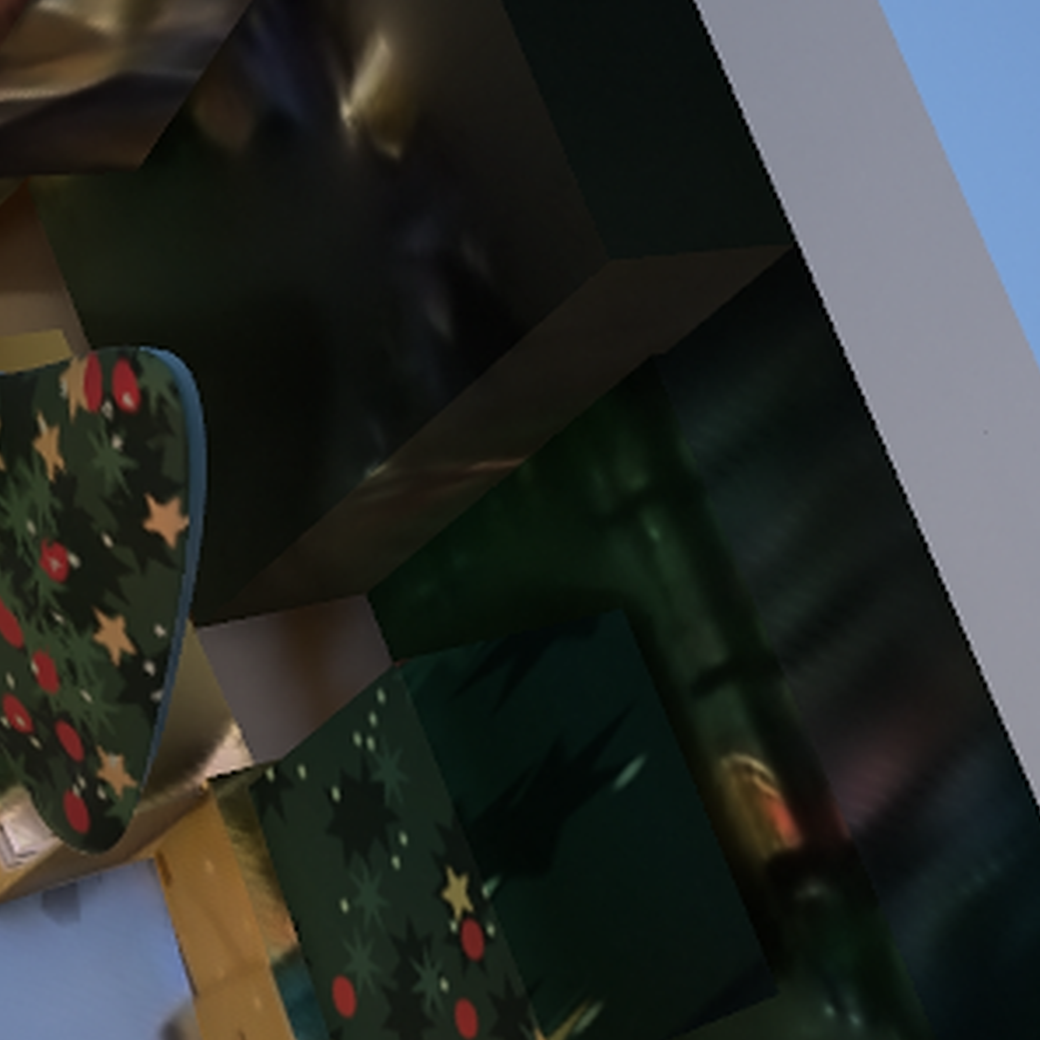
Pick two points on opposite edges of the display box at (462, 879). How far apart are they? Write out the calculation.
Actual span ≈ 14.5 cm
Edge pixels: (189, 989), (696, 786)
Span in the image = √((696 - 189)² + (989 - 786)²) = 546 px
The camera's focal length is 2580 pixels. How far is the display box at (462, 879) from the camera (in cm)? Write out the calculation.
Distance = focal length × actual span / span in the image = 2580 × 14.5 / 546 = 68.5 cm
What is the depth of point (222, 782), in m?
0.667
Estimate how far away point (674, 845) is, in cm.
66.1
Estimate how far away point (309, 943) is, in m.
0.663
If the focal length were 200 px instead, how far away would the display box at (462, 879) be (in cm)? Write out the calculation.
Distance = focal length × actual span / span in the image = 200 × 14.5 / 546 = 5.3 cm
